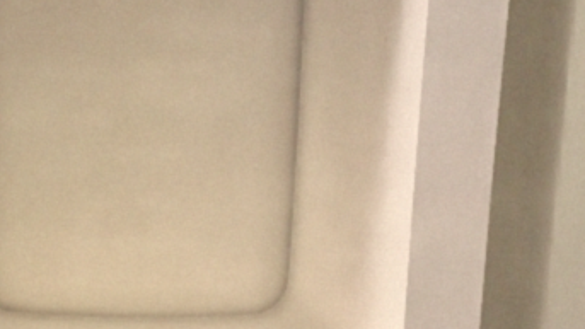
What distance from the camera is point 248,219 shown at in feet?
1.304

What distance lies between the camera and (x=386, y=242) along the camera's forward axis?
244 mm

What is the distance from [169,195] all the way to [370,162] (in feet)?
0.540

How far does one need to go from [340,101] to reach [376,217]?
0.079 meters

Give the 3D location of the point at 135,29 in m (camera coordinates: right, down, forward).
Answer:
(-0.098, -0.084, 0.378)

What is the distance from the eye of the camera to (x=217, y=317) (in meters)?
0.391

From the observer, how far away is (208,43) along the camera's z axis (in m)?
0.388

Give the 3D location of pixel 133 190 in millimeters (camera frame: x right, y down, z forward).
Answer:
(-102, 16, 380)

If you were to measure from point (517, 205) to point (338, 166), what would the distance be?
0.280 ft

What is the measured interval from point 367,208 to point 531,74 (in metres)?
0.082

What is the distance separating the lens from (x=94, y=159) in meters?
0.374

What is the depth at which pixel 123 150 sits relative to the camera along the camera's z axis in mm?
378

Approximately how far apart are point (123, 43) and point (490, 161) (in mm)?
241

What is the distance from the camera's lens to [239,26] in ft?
1.287

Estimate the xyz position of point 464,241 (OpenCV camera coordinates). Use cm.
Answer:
(6.1, 2.8, 22.7)

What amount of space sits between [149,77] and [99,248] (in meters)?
0.114

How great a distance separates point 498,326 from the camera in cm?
27.0

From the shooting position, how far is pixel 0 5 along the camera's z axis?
0.359 m
